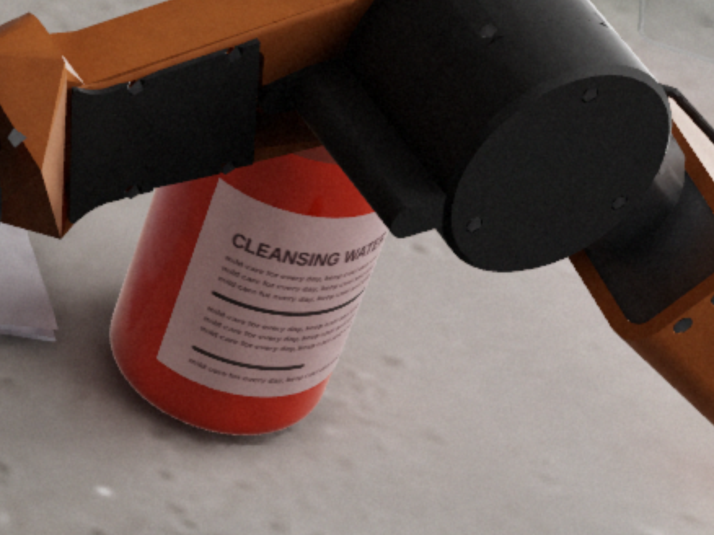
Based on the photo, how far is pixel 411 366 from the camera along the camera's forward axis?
3.826 ft

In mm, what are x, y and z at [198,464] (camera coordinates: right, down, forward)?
(-47, 59, 1099)

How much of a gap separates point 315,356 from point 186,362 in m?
0.039

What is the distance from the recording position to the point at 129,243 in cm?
117.2

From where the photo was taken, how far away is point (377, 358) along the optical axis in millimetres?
1164

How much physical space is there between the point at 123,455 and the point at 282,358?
5.6cm

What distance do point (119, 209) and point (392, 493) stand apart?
14.1cm

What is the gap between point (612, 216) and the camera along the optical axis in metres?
0.758

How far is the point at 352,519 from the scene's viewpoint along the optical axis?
1.101 meters

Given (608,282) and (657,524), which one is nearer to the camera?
(608,282)

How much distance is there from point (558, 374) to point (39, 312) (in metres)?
0.174

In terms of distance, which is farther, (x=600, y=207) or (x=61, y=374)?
(x=61, y=374)

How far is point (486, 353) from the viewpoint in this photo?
1.183 metres

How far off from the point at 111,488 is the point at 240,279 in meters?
0.072

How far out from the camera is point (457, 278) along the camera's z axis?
1210mm

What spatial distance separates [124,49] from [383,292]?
46.5 centimetres

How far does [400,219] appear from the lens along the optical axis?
0.726 meters

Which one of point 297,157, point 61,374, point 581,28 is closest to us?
point 581,28

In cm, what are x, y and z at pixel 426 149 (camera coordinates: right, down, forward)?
(1.4, -2.3, 73.3)

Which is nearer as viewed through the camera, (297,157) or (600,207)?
(600,207)

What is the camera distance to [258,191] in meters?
1.053

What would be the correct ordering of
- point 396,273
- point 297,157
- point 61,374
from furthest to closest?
point 396,273
point 61,374
point 297,157

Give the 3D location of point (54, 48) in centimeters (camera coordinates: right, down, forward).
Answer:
(-5.9, -4.3, 72.0)
